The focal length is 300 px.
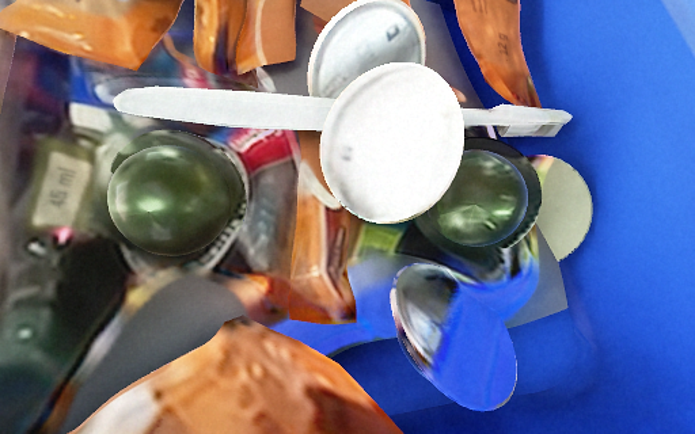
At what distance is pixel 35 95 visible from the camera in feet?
0.40

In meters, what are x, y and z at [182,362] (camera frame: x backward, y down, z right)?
(-0.080, 0.039, -0.045)

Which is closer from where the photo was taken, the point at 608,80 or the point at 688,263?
the point at 688,263

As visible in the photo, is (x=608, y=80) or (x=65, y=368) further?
(x=608, y=80)

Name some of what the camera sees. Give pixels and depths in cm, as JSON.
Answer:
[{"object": "white utensil", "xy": [299, 107], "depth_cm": 11.9}]

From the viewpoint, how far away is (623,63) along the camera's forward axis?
0.405ft

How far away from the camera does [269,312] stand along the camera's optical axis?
116 mm

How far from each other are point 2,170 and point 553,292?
0.736ft

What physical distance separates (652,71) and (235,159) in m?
0.17

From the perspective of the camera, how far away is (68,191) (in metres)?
0.11

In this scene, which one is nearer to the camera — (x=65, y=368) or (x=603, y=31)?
(x=65, y=368)

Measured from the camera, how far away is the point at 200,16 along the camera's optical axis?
12.8 centimetres

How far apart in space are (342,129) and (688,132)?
4.86 inches

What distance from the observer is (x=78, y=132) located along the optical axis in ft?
0.39

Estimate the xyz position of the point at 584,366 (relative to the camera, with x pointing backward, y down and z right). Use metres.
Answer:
(-0.136, 0.068, 0.108)

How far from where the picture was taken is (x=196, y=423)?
0.07 m

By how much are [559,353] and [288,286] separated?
129 millimetres

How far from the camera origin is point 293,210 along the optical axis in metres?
0.13
